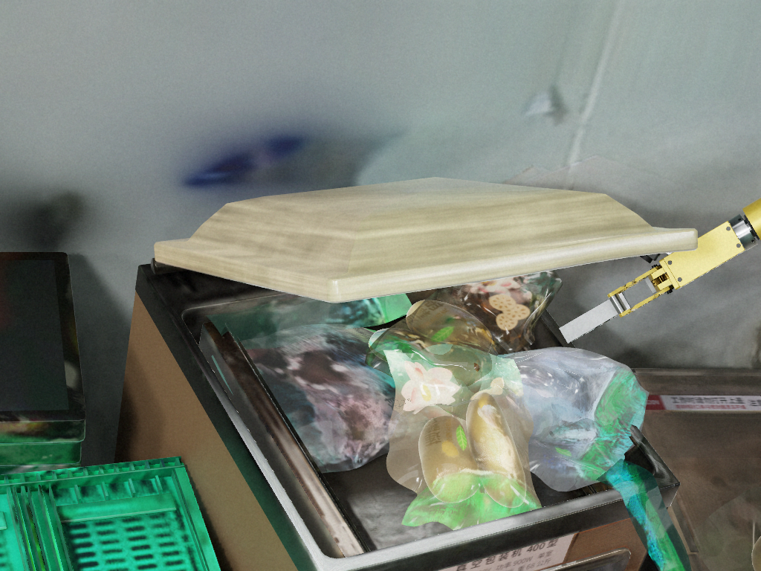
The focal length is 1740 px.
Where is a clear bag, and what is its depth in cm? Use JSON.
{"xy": [576, 395], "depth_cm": 216.7}
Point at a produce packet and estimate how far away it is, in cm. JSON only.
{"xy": [479, 437], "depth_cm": 204.6}
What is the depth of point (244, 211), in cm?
207.5
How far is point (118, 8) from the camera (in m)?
2.181
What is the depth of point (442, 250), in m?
1.826
